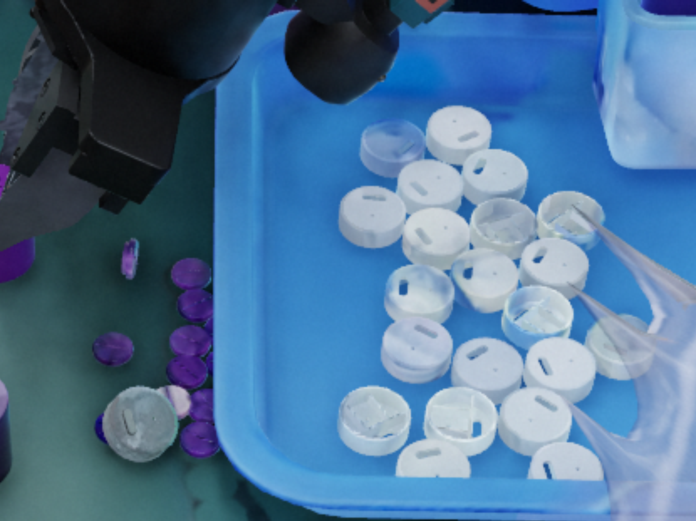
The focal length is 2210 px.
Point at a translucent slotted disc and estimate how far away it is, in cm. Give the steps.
Pixel: (383, 151)
Edge pixels: (360, 147), (425, 147)
Size in the image = 425 - 360 = 65 px
True size ≈ 2.3 cm
Depth = focal length · true size / size in the image = 2210 · 2.3 / 65 = 78.2 cm
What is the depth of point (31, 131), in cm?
65.5
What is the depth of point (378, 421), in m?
0.71
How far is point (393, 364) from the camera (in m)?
0.72
